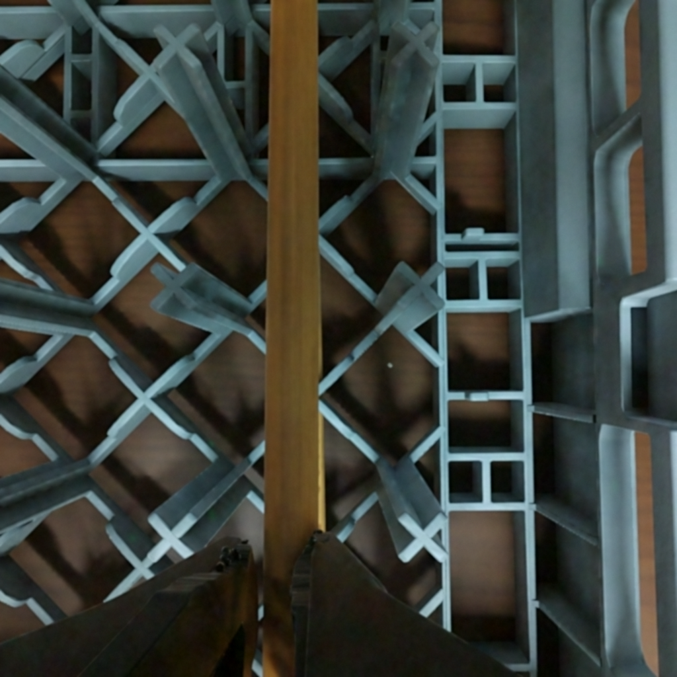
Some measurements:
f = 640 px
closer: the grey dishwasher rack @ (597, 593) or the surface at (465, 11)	grey dishwasher rack @ (597, 593)
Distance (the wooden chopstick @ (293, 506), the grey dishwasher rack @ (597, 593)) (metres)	0.135
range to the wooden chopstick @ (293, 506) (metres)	0.089
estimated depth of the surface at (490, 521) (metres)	0.227
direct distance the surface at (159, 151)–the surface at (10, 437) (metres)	0.116
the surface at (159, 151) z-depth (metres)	0.235
